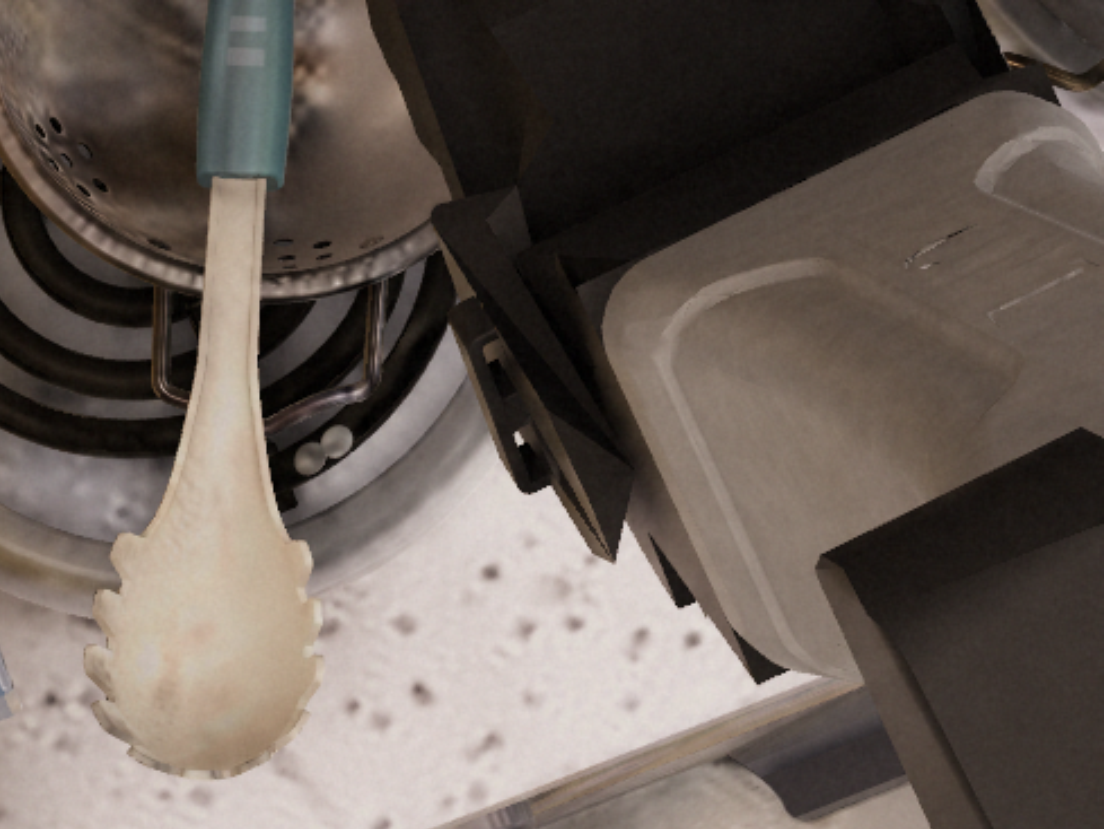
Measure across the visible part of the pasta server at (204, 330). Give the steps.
Actual size ≈ 12.3 cm
Edges: (204, 31), (204, 780)
Size in the image = 780 - 31 = 749 px
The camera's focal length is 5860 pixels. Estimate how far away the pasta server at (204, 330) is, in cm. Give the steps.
Depth = focal length · actual size / size in the image = 5860 · 12.3 / 749 = 96.2 cm
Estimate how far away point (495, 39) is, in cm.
79.7
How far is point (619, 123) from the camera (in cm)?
78.2
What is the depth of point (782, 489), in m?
0.701
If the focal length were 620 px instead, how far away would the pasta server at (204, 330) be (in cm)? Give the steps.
Depth = focal length · actual size / size in the image = 620 · 12.3 / 749 = 10.2 cm
